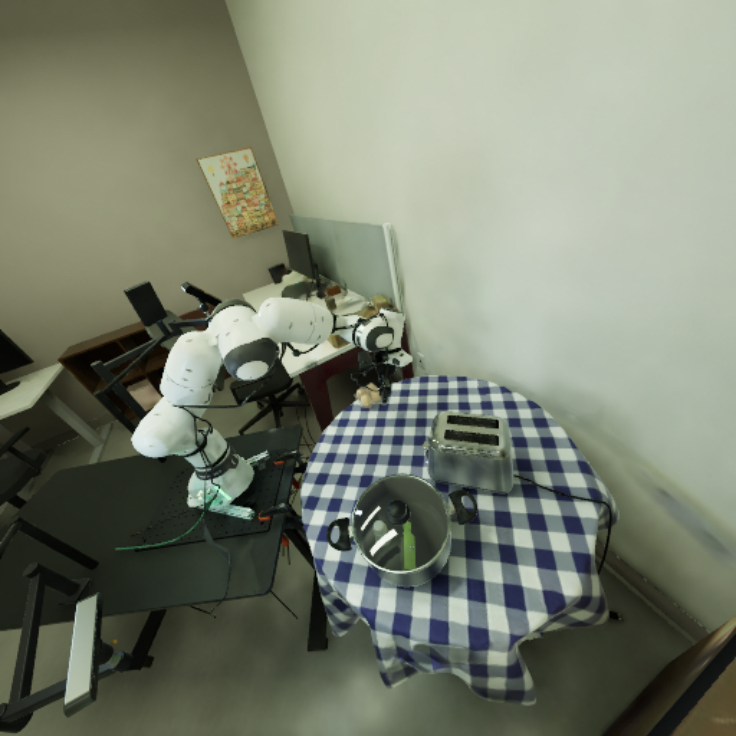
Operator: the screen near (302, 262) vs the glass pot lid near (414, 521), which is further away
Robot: The screen.
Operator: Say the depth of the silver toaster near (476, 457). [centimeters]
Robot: Around 76 centimetres.
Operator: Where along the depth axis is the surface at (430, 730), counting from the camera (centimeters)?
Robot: Around 99 centimetres.
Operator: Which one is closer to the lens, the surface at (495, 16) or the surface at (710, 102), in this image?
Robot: The surface at (710, 102).
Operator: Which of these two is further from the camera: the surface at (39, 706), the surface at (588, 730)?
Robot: The surface at (588, 730).
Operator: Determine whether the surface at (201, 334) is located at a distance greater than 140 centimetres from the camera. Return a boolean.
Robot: False
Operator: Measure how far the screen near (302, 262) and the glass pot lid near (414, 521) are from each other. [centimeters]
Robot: Around 225 centimetres.
